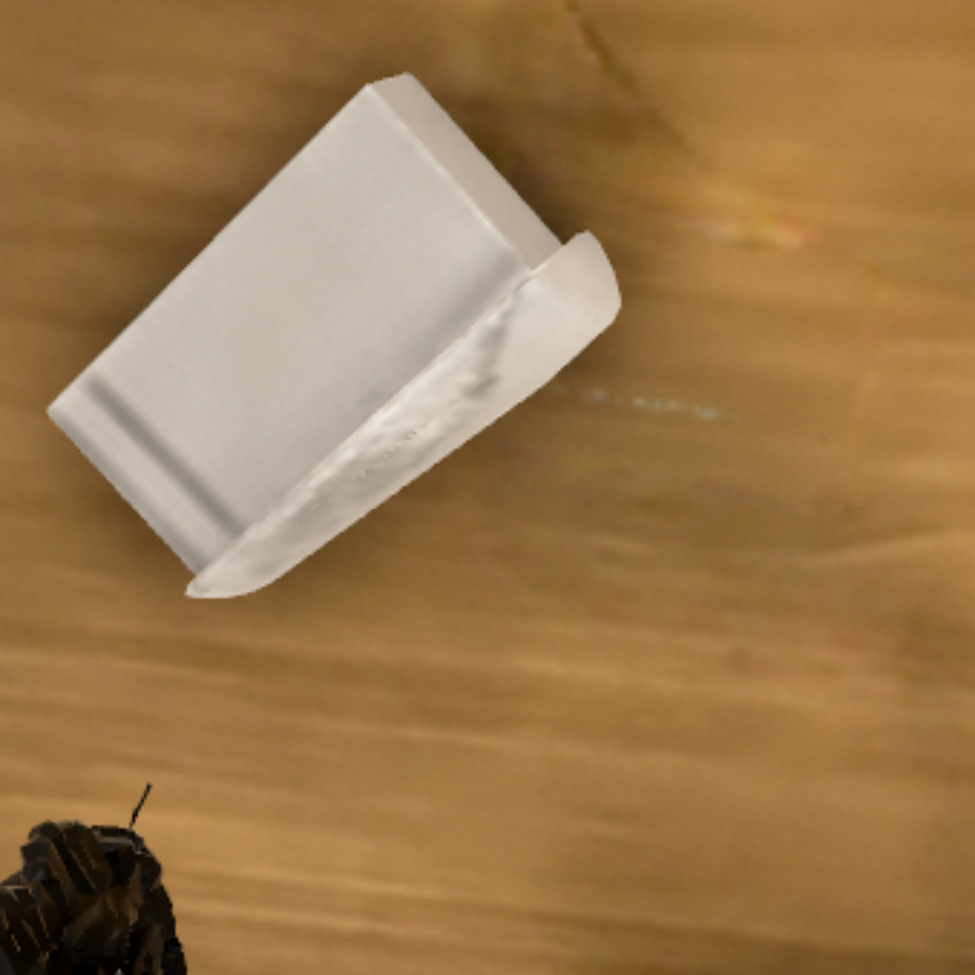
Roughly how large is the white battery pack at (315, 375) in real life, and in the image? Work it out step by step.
Physical size ~ 5.1 cm
Edge pixels: (158, 533), (507, 184)
Size in pixels = sqrt((507 - 158)**2 + (533 - 184)**2) = 494 px
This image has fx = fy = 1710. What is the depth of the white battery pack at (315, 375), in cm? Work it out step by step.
Distance from the camera = focal length * physical size / size in pixels = 1710 * 5.1 / 494 = 17.7 cm
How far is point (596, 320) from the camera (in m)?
0.162
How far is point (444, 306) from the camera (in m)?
0.163
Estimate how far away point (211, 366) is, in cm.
17.1
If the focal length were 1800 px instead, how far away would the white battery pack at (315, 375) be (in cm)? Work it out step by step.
Distance from the camera = focal length * physical size / size in pixels = 1800 * 5.1 / 494 = 18.6 cm
